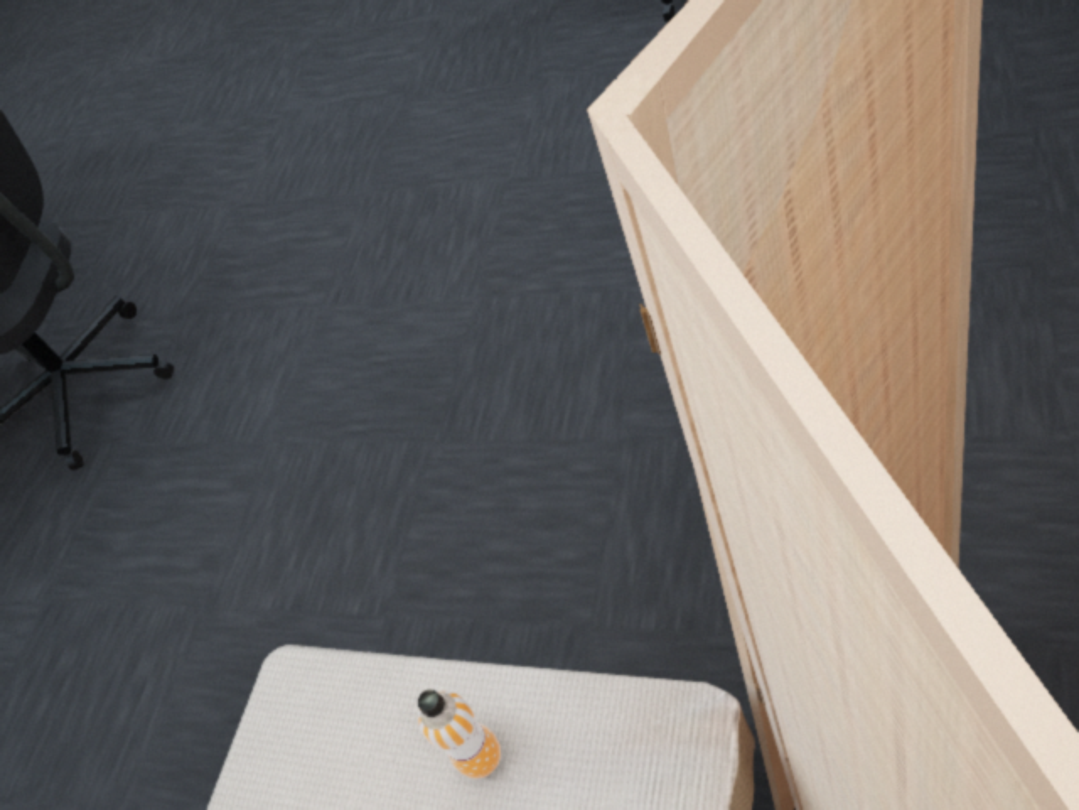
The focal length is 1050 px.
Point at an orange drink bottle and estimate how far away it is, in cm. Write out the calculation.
Position in the image: (466, 745)
Endpoints: (445, 752), (477, 720)
Span in pixels = sqrt((477 - 445)^2 + (752 - 720)^2) = 45 px
Actual span: about 5.5 cm
Depth = focal length * actual span / span in pixels = 1050 * 5.5 / 45 = 128.3 cm
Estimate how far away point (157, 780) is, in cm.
235.8
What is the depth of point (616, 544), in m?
2.40
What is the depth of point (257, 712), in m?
1.56
